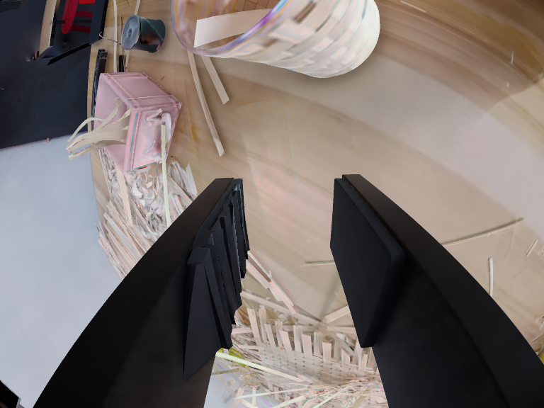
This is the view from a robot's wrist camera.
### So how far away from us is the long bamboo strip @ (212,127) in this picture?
224 mm

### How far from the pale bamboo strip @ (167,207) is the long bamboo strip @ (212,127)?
115 mm

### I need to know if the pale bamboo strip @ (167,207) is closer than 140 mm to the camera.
Nope

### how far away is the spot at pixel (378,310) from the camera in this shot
39 mm

